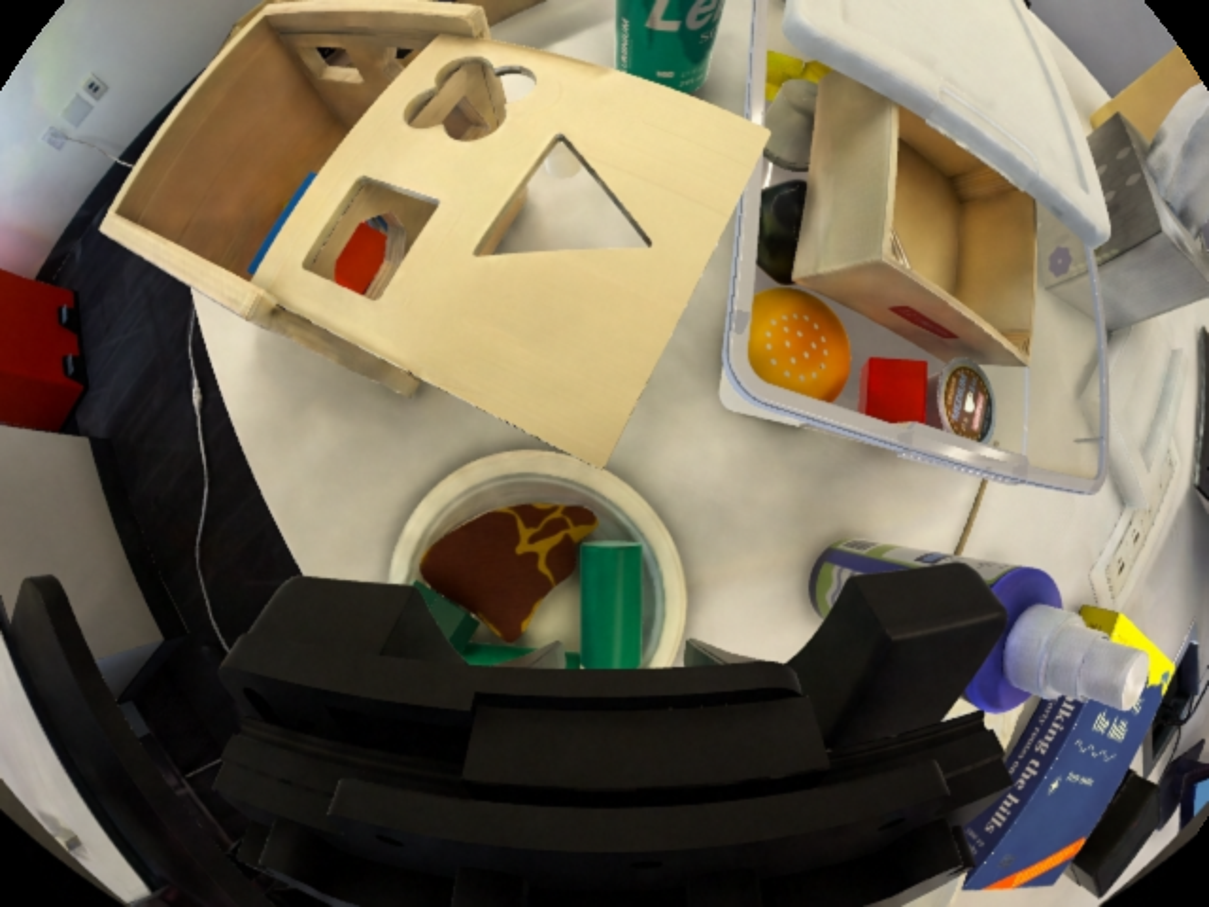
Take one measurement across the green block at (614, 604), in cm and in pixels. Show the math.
Real size ≈ 2.8 cm
Opposite edges: (580, 604), (641, 604)
Size in pixels = 641 − 580 = 61 px
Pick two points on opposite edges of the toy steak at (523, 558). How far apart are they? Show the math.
Real size ≈ 5.3 cm
Opposite edges: (472, 517), (556, 585)
Size in pixels = √((556 − 472)² + (585 − 517)²) = 108 px
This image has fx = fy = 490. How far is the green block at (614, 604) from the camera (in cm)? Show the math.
Depth = focal length × real size / size in pixels = 490 × 2.8 / 61 = 22.5 cm
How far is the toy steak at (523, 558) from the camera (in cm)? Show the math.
Depth = focal length × real size / size in pixels = 490 × 5.3 / 108 = 24.0 cm
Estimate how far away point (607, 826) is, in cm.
2.6
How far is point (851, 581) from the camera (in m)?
0.049
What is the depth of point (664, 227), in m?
0.124
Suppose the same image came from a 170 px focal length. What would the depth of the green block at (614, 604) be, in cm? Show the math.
Depth = focal length × real size / size in pixels = 170 × 2.8 / 61 = 7.8 cm
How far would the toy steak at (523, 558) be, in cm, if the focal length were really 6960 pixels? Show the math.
Depth = focal length × real size / size in pixels = 6960 × 5.3 / 108 = 341.6 cm
